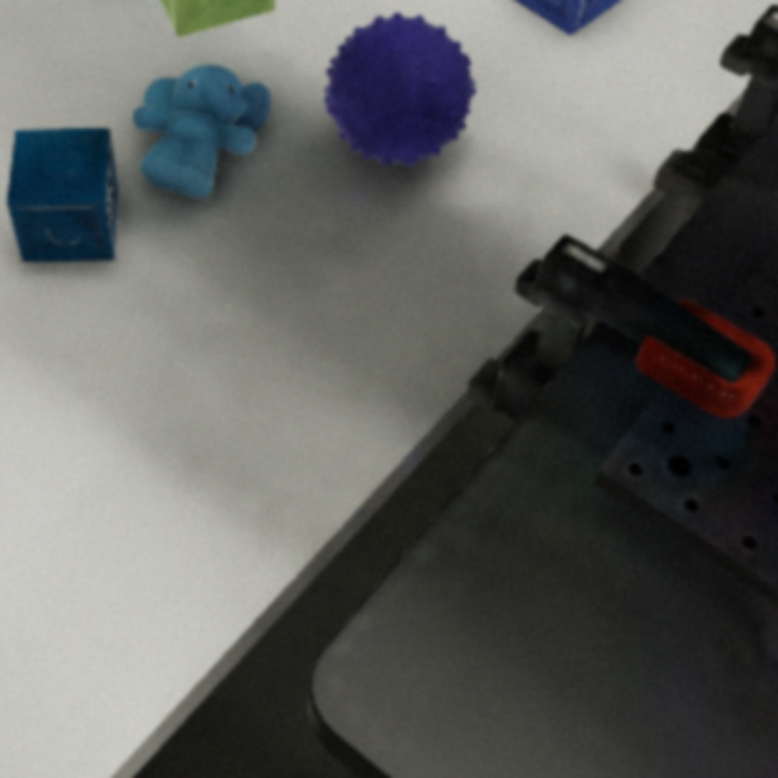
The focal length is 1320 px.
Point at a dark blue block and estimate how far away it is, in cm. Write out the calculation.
Location: (71, 180)
Opposite edges: (62, 128), (62, 261)
Size in the image = 261 - 128 = 133 px
Real size: about 7.5 cm
Distance from the camera = focal length * real size / size in the image = 1320 * 7.5 / 133 = 74.4 cm
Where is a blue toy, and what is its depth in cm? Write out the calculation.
Location: (190, 139)
Opposite edges: (166, 190), (223, 65)
Size in the image = sqrt((223 - 166)^2 + (190 - 65)^2) = 137 px
Real size: about 8.6 cm
Distance from the camera = focal length * real size / size in the image = 1320 * 8.6 / 137 = 82.9 cm
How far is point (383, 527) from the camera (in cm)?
146.8
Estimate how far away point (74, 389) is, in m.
0.71
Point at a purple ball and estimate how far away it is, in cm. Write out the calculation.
Location: (424, 89)
Opposite edges: (400, 12), (400, 163)
Size in the image = 163 - 12 = 151 px
Real size: about 8.4 cm
Distance from the camera = focal length * real size / size in the image = 1320 * 8.4 / 151 = 73.4 cm
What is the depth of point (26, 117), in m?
0.82
